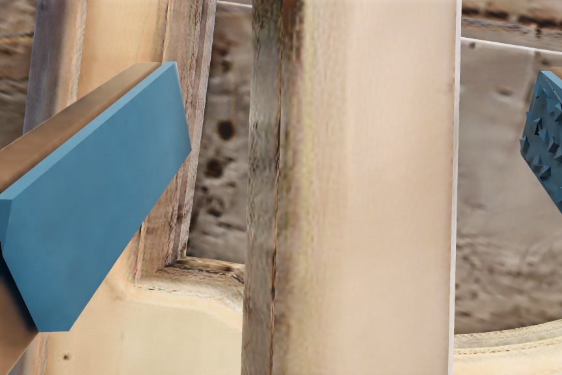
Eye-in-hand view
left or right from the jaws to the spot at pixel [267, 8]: Left
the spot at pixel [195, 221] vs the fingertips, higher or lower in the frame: Lower
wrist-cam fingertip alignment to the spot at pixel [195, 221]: Left 0.068 meters and down 0.081 meters
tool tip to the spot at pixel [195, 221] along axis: 0.071 meters
